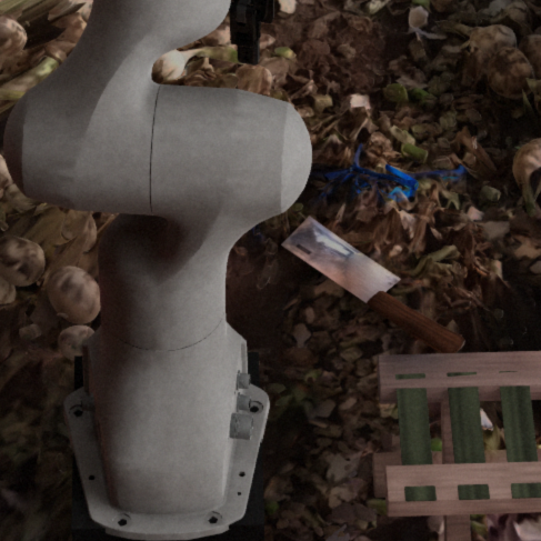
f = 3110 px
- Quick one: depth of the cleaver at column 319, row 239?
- The cleaver at column 319, row 239 lies at roughly 316 cm from the camera.
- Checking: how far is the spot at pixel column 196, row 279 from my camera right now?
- From where the picture was taken, the spot at pixel column 196, row 279 is about 265 cm away.
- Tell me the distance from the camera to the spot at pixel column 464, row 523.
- The spot at pixel column 464, row 523 has a depth from the camera of 289 cm.
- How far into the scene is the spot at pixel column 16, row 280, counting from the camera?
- In this image, the depth of the spot at pixel column 16, row 280 is roughly 307 cm.
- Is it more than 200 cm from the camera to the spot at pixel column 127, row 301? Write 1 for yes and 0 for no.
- 1
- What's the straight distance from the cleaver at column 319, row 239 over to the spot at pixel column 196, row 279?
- Between the cleaver at column 319, row 239 and the spot at pixel column 196, row 279, the distance is 53 cm.
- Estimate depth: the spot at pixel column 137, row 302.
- The scene depth at the spot at pixel column 137, row 302 is 267 cm.
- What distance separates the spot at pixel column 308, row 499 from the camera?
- The spot at pixel column 308, row 499 lies at roughly 299 cm from the camera.
